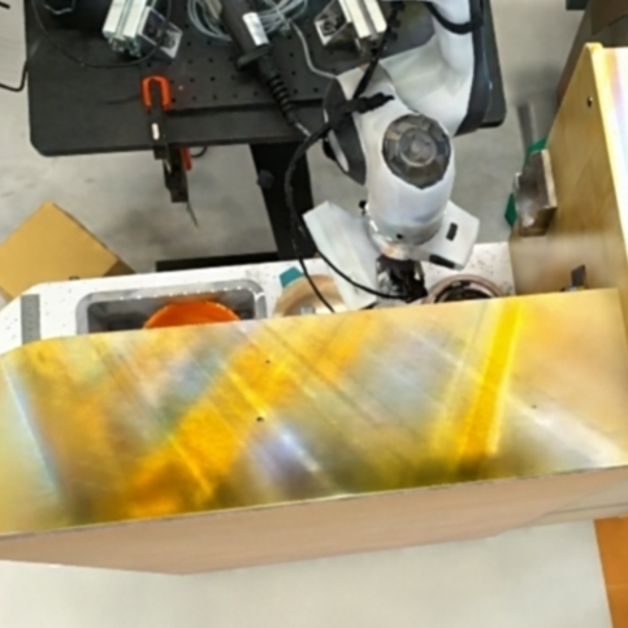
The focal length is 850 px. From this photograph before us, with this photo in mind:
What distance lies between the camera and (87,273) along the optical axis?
1667 millimetres

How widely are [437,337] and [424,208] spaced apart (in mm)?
181

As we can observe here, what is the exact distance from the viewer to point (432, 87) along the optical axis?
90.7 cm

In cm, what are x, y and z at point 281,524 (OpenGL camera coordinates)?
(-3.4, -21.6, -86.1)

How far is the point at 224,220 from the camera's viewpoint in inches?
74.22

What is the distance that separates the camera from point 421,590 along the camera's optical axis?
1.610 meters

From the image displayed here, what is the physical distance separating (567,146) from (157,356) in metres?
0.465

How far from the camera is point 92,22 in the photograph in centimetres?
120.1

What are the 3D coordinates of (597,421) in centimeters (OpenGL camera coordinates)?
(24.9, -9.3, -71.6)

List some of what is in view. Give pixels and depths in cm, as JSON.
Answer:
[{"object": "black handheld controller", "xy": [241, 17], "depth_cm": 112.6}]

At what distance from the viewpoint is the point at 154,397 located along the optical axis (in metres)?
0.747

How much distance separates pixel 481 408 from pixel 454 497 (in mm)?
113

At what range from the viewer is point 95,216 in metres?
1.903

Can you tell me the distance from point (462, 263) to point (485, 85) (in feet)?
0.622

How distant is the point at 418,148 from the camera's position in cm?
85.0
